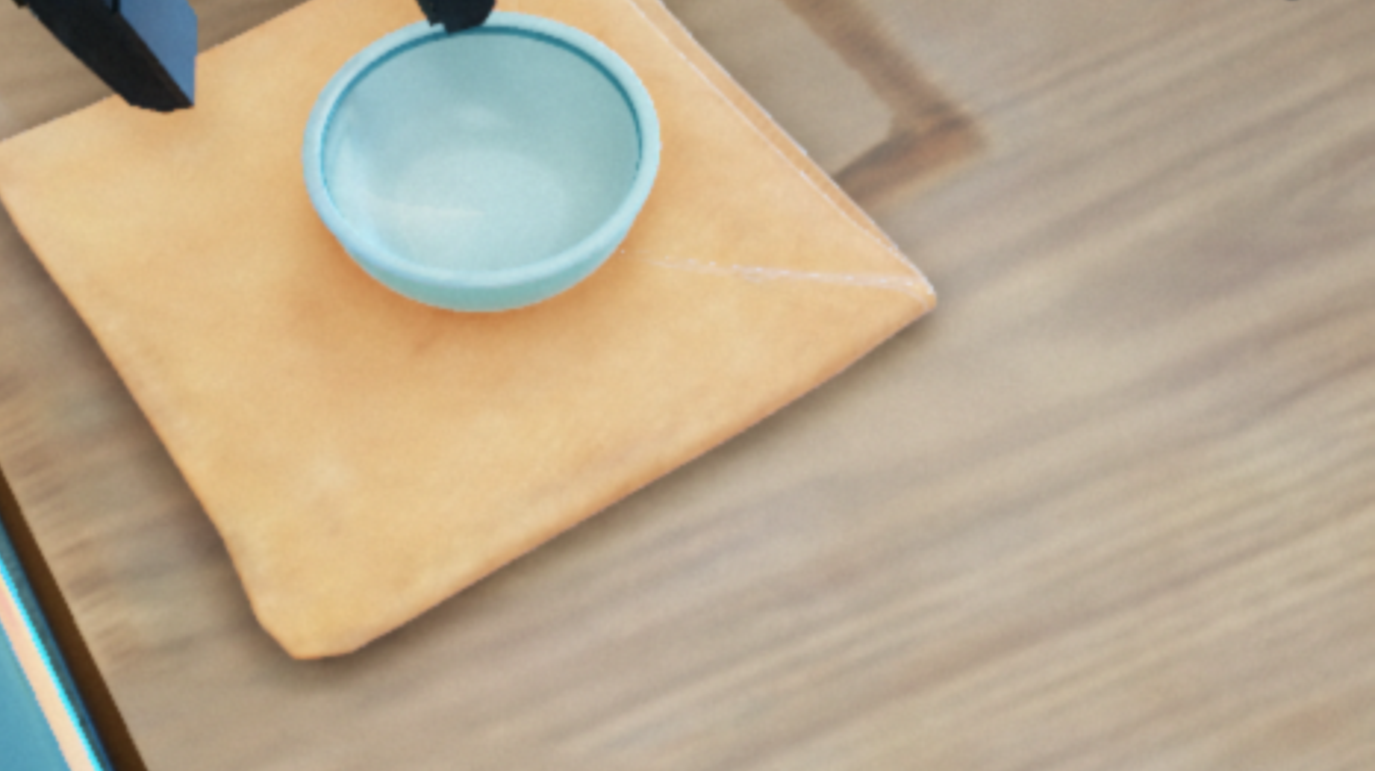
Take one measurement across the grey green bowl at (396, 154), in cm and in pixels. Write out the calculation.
True size ≈ 7.1 cm
Edges: (303, 161), (659, 161)
Size in pixels = 659 − 303 = 356 px
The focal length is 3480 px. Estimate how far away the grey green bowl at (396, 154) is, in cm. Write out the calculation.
Depth = focal length × true size ÷ size in pixels = 3480 × 7.1 ÷ 356 = 69.4 cm
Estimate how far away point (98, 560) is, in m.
0.673
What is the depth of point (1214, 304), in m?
0.697
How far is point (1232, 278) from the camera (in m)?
0.701
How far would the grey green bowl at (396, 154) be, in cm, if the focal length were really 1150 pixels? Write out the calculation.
Depth = focal length × true size ÷ size in pixels = 1150 × 7.1 ÷ 356 = 22.9 cm
